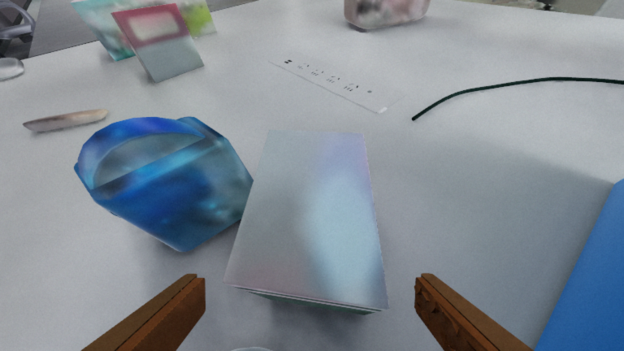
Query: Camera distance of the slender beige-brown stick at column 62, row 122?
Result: The distance from the camera to the slender beige-brown stick at column 62, row 122 is 302 mm.
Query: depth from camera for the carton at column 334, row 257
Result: The camera sees the carton at column 334, row 257 at a depth of 88 mm.
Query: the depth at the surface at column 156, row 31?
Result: The range from the camera to the surface at column 156, row 31 is 352 mm.
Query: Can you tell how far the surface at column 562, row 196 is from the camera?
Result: As far as I can tell, the surface at column 562, row 196 is 182 mm from the camera.
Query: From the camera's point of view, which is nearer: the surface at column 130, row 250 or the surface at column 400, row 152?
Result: Comparing the surface at column 130, row 250 with the surface at column 400, row 152, the nearer to the camera is the surface at column 130, row 250.
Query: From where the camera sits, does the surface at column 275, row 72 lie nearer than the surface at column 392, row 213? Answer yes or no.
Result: No.
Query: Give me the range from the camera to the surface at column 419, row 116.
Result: The scene depth at the surface at column 419, row 116 is 264 mm.
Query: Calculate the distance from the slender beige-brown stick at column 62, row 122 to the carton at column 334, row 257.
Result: Measured point to point, the slender beige-brown stick at column 62, row 122 and the carton at column 334, row 257 are 458 mm apart.
